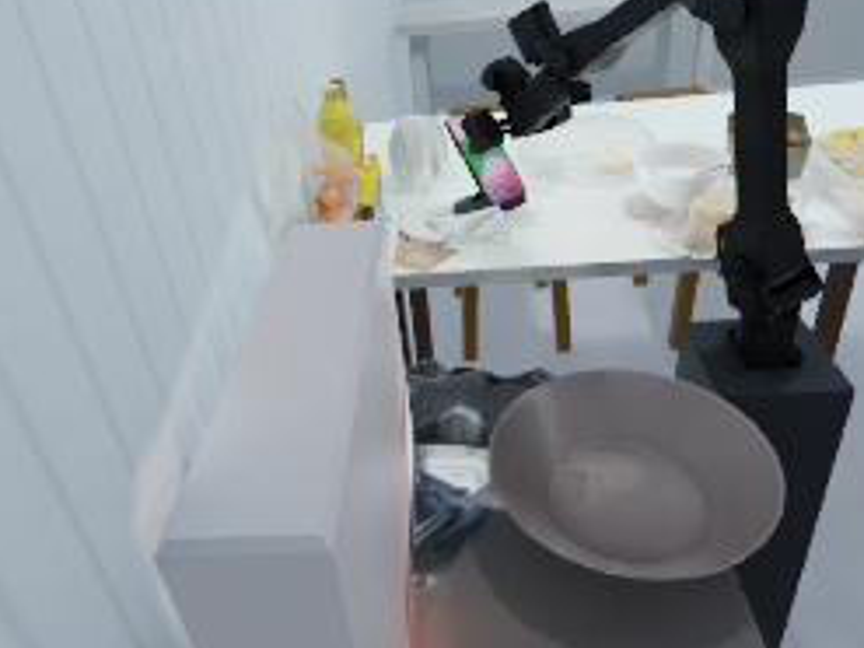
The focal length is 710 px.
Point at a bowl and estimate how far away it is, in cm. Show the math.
Location: (666, 516)
Edges: (490, 474), (783, 474)
Apparent size = 783 - 490 = 293 px
Actual size: about 23.6 cm
Distance = focal length * actual size / apparent size = 710 * 23.6 / 293 = 57.2 cm
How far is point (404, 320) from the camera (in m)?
1.193
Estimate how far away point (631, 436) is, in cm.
68.5
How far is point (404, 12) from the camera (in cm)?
274.4
